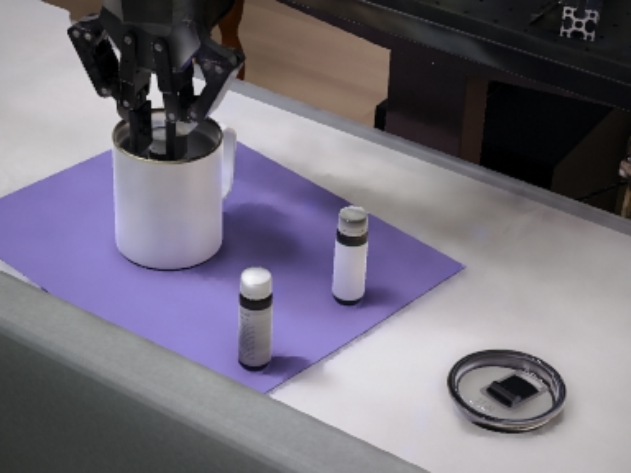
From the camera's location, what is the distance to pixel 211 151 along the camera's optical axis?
1.188m

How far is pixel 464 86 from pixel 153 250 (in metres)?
0.422

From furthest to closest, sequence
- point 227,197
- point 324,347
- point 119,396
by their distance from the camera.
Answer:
1. point 227,197
2. point 324,347
3. point 119,396

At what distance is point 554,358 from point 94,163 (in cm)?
44.3

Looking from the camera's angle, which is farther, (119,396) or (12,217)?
(12,217)

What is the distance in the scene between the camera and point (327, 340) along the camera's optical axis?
1163 millimetres

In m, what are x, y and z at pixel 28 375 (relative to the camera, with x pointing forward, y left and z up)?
(0.512, 0.093, -0.045)

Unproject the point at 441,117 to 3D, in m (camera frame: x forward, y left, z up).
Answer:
(1.536, -0.123, 0.116)

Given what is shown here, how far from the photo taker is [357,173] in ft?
4.484

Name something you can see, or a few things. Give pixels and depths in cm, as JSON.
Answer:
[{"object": "bottle", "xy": [345, 284], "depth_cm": 118.7}]

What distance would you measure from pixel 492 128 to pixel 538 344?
0.738 meters

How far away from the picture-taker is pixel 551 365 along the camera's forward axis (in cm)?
115.4

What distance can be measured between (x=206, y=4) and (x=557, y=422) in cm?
64.3

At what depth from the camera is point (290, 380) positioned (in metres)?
1.128

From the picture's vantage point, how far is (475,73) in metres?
1.486

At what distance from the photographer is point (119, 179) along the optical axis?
1.203 m

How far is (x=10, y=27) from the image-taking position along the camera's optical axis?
1571 millimetres

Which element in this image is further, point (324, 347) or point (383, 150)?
point (383, 150)
